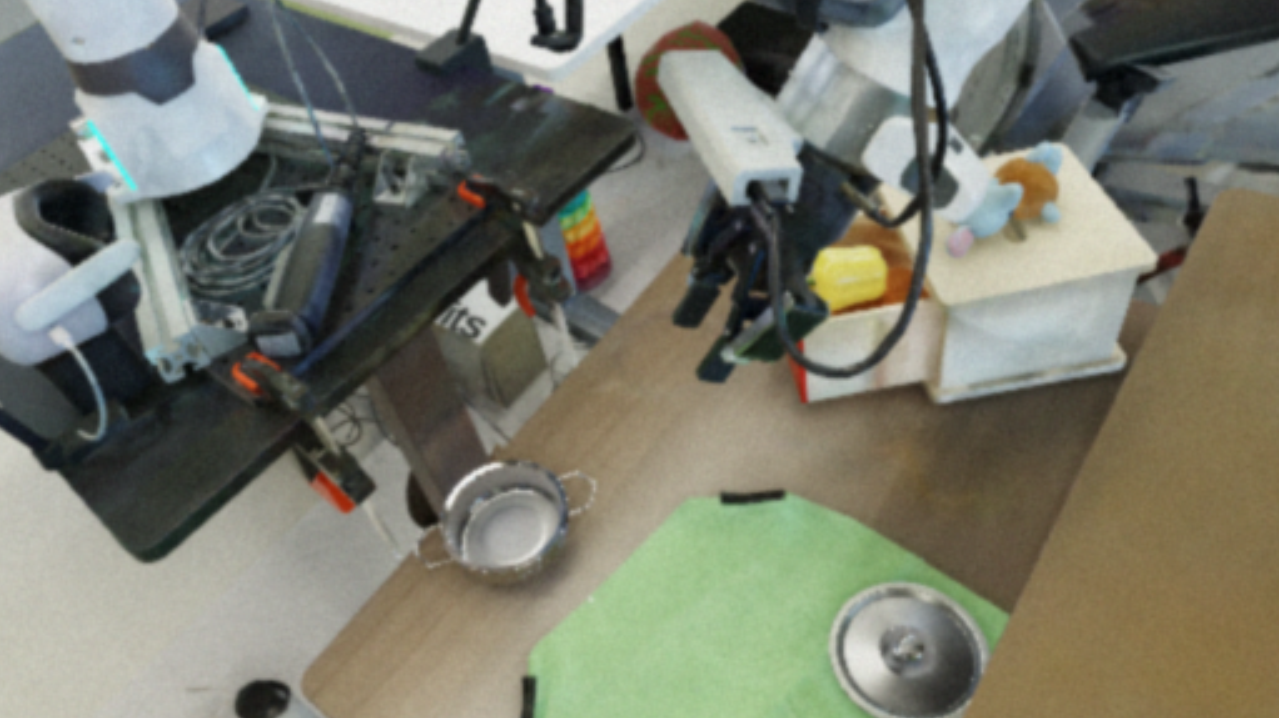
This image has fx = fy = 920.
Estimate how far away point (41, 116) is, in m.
1.202
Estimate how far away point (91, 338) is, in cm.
75.4
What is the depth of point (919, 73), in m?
0.405
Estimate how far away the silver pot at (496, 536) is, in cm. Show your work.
Actual span ≈ 9.9 cm
Edges: (455, 485), (557, 555)
Span in the image = sqrt((557 - 455)^2 + (555 - 485)^2) = 124 px
Depth = focal length * actual span / span in the image = 920 * 9.9 / 124 = 73.5 cm
